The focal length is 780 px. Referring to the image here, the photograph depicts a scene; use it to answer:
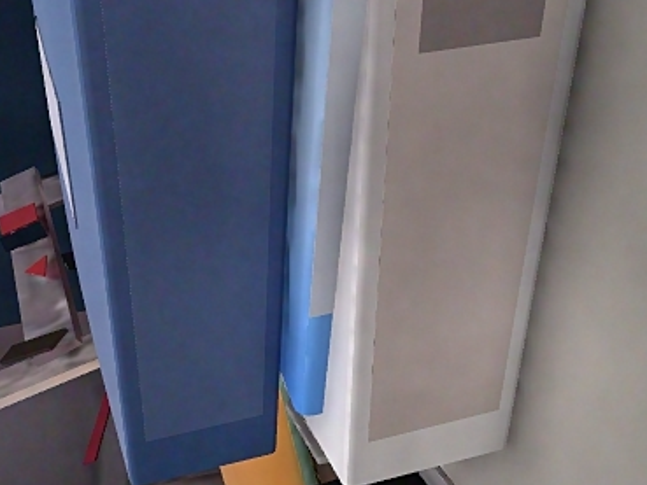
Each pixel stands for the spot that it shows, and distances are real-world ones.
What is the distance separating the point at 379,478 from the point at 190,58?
0.512 feet

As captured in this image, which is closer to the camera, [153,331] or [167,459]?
[153,331]

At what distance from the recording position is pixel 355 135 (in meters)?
0.20

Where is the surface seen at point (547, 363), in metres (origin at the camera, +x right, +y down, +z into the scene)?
(0.068, 0.037, 0.257)

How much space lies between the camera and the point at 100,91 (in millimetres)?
188

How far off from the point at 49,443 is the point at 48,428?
0.05 m

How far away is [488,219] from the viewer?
0.23 metres

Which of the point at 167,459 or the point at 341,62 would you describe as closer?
the point at 341,62

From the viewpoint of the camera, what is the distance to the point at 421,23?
0.19 metres

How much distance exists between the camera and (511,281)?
24.6cm

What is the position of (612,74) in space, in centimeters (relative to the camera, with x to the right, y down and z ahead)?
(7.1, -4.2, 20.7)

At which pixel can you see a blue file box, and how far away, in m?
(186,147), 0.207 m

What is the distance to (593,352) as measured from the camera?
23.6 cm

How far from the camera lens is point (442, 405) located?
0.26 m

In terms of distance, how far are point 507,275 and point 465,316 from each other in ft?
0.06

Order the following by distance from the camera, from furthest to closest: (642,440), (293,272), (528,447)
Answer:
(528,447), (293,272), (642,440)

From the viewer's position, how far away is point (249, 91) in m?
0.20

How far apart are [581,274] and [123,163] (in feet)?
0.43
